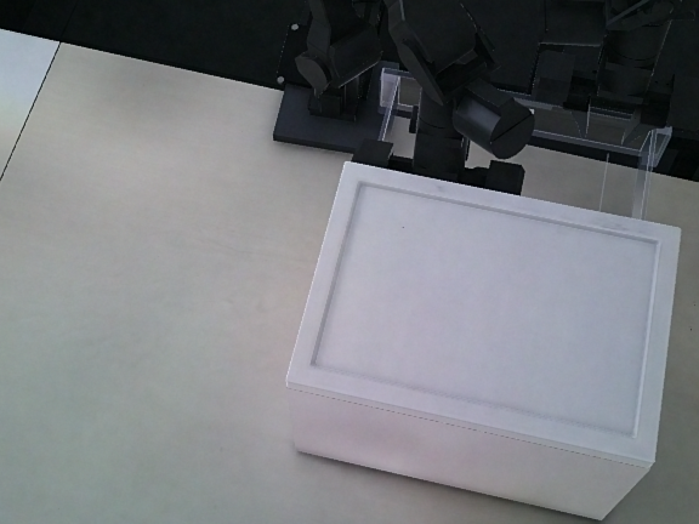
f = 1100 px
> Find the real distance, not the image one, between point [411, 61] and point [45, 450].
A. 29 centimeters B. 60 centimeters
B. 60 centimeters
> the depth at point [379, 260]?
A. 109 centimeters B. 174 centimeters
A. 109 centimeters
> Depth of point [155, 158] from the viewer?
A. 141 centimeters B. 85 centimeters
A. 141 centimeters
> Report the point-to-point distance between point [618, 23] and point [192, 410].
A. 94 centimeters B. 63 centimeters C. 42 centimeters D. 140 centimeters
B. 63 centimeters
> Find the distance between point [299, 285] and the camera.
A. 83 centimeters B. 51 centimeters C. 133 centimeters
C. 133 centimeters
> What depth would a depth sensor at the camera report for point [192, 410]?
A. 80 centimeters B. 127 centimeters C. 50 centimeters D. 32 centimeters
B. 127 centimeters
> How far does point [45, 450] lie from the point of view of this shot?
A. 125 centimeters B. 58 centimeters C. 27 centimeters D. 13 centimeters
A. 125 centimeters
